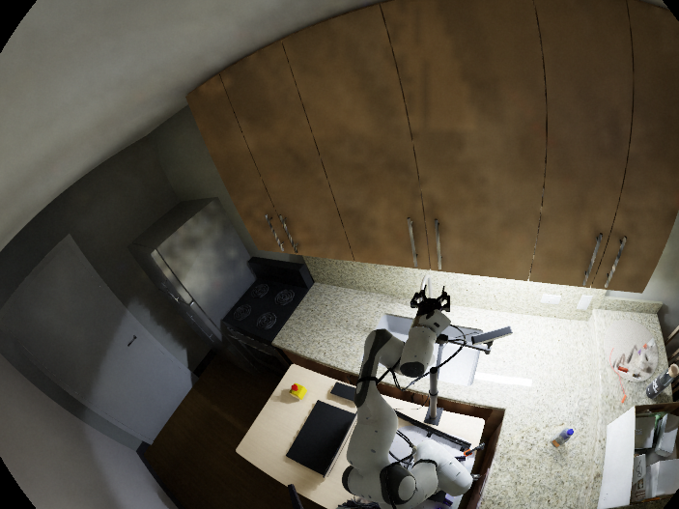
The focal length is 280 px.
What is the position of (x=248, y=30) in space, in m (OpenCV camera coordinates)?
(-0.232, -0.556, 0.509)

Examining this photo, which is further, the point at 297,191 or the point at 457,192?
the point at 297,191

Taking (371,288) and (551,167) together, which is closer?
(551,167)

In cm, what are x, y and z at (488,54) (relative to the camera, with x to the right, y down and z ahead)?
(37.6, -51.6, 51.1)

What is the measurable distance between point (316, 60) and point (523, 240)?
91.0 centimetres

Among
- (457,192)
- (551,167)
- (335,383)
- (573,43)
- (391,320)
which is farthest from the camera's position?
(391,320)

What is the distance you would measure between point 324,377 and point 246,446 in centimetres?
64.2

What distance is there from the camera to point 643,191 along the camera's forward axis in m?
0.453

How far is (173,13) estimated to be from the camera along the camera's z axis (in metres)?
0.242

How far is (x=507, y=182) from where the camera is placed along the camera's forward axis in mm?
717

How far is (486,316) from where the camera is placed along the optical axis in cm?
147.5

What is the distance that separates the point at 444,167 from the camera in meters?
0.797

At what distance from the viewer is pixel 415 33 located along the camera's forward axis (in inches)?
22.06

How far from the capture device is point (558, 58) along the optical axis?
413 mm

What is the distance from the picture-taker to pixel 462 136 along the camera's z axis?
704 millimetres

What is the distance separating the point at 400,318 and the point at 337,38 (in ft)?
5.084

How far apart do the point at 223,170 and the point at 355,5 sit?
1.032m
